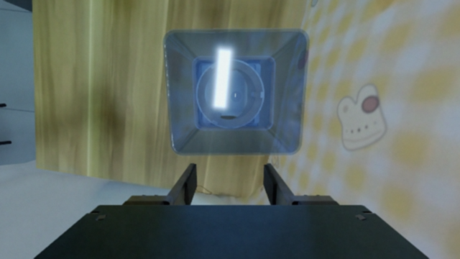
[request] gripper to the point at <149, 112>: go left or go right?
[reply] Left.
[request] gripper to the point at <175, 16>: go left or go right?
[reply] Left.
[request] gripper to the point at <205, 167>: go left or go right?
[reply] Left.
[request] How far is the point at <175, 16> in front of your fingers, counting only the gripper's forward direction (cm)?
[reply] 27.6 cm.
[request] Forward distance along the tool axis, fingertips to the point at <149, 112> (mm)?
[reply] 276 mm.
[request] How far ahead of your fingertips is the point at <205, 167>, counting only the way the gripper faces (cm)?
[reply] 27.6 cm.
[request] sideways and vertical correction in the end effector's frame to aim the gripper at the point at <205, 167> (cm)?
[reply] Left 6.5 cm / down 11.3 cm.
